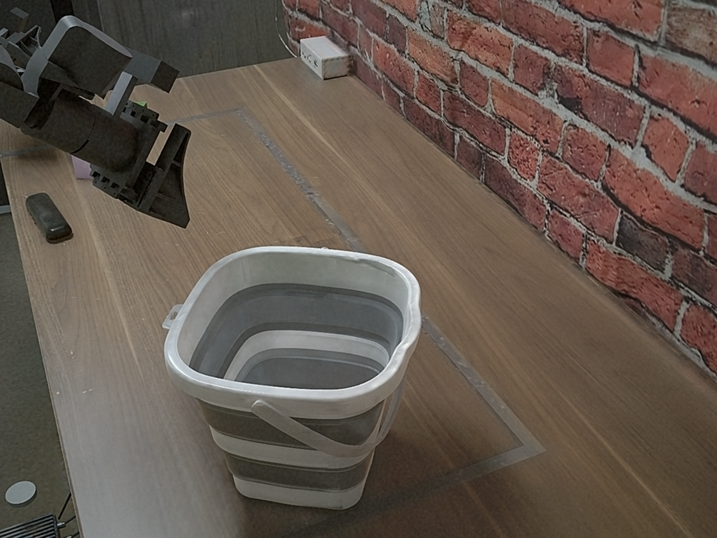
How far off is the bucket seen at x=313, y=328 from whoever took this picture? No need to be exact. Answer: 1.0m
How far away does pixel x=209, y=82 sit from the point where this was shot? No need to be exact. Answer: 1.9m
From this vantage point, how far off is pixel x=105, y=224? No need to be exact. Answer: 1.4m
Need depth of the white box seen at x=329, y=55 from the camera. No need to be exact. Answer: 1.9m
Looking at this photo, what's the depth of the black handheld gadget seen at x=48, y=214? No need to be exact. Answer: 1.4m
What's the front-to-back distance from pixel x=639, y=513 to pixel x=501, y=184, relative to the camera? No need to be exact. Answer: 0.5m
